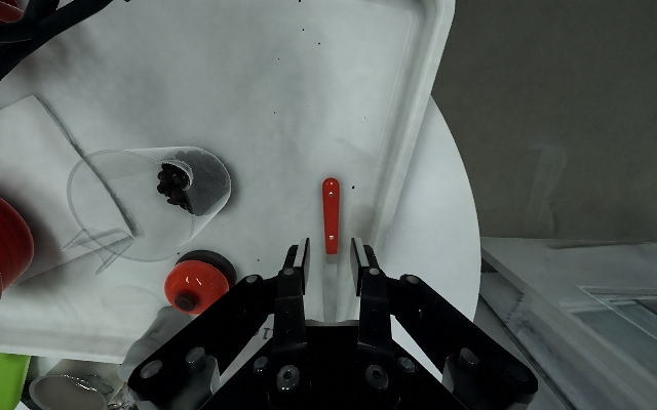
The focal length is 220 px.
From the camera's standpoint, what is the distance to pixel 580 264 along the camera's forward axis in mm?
876

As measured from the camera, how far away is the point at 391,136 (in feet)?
0.69

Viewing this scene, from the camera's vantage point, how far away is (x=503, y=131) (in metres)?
0.91

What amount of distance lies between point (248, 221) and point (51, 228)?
211mm

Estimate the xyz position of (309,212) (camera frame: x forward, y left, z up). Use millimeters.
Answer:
(242, 21, -8)

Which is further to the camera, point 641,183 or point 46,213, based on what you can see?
point 641,183

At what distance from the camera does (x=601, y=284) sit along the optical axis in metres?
0.77

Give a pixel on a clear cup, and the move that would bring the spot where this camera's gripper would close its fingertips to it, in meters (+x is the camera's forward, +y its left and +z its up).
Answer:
(103,198), offset (0.001, 0.169, 0.038)

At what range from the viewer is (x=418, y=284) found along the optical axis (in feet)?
0.37

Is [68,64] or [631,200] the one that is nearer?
[68,64]

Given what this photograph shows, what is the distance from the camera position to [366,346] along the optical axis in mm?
73

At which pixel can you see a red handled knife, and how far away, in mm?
(327, 188), 221 mm

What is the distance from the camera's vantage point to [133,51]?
19.0cm

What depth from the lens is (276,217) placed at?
244 millimetres

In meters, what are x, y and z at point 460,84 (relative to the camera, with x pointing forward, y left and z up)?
(0.853, -0.502, 0.459)

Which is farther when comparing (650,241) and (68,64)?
(650,241)

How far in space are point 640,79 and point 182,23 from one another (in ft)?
4.93

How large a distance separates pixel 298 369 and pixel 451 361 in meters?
0.06

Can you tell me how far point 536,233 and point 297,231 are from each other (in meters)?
1.33
